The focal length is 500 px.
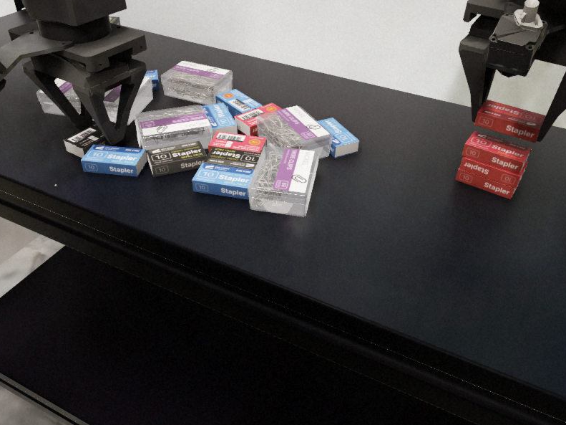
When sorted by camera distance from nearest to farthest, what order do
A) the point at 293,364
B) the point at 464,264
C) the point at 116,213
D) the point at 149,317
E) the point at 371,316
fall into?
1. the point at 371,316
2. the point at 464,264
3. the point at 116,213
4. the point at 293,364
5. the point at 149,317

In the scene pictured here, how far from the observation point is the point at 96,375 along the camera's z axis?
81.3 cm

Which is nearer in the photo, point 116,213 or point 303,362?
point 116,213

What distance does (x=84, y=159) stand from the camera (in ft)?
1.49

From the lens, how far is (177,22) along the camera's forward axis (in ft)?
2.35

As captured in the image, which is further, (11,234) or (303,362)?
(11,234)

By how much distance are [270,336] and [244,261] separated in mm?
533

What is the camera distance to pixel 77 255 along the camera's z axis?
3.353 feet

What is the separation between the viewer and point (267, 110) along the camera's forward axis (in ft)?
1.74

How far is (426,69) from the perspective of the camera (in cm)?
59.0

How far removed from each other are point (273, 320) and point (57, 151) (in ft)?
0.89

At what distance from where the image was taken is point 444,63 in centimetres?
57.7

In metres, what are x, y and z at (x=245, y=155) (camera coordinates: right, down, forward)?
(-0.034, -0.052, 0.463)

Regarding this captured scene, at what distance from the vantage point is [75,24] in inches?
15.15

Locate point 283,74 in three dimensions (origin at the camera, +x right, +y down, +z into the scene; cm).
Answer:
(0.1, -17.4, 63.4)

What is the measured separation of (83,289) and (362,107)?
65.7 cm

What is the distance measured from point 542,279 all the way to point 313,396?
507 mm
